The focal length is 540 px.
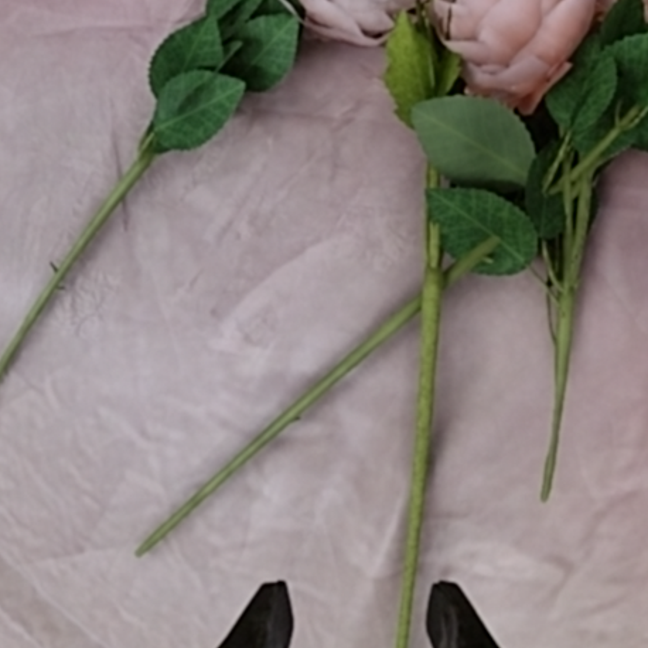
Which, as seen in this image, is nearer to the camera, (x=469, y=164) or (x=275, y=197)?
(x=469, y=164)

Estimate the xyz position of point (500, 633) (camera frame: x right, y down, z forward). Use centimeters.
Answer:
(8.0, 14.7, 21.4)

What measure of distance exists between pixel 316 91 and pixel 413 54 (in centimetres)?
6.7

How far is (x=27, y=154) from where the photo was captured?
0.27 meters

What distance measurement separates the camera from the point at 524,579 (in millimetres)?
213

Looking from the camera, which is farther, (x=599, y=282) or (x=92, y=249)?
(x=92, y=249)

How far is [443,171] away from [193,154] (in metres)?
0.13

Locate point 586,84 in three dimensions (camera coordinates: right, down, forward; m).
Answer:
(0.099, -0.090, 0.171)

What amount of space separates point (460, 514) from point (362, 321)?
0.10m

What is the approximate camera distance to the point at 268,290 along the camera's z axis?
0.773ft

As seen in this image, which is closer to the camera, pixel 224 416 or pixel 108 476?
pixel 224 416

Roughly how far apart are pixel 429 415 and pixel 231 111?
0.476 feet

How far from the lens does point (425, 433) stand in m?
0.20

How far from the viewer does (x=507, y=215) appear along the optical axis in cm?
18.5

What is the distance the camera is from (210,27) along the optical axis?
191 millimetres

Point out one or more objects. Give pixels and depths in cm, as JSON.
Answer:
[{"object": "white peony spray", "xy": [603, 105], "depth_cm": 16.3}]

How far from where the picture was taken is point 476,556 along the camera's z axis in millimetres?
222

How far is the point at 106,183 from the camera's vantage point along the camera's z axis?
263 millimetres
